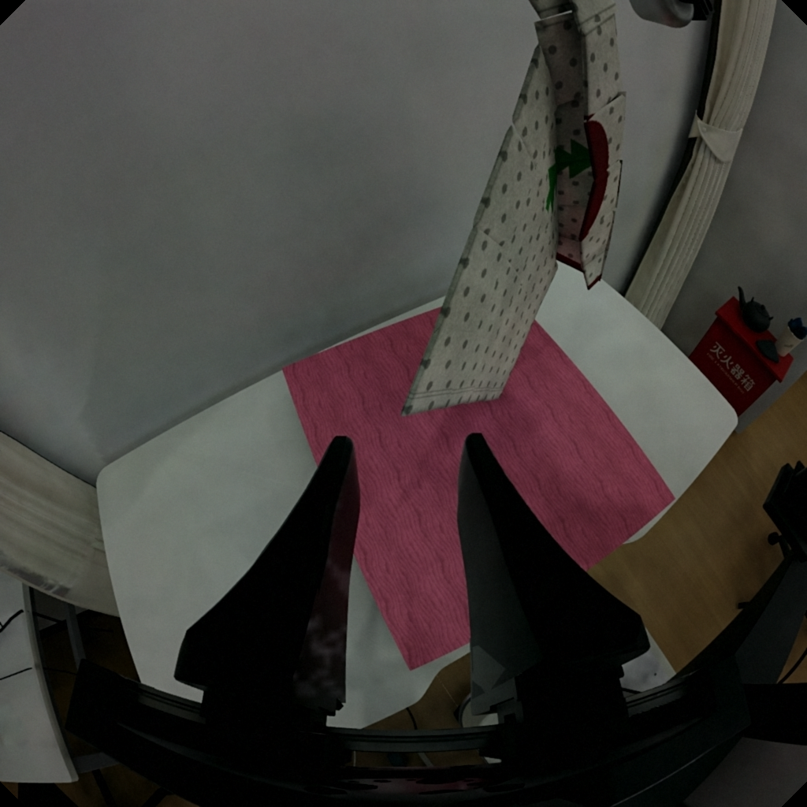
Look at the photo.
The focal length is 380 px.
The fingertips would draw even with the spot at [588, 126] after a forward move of 24.7 centimetres.
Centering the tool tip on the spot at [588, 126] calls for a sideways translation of 14.9 centimetres right.
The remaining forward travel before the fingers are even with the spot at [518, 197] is 22.3 centimetres.
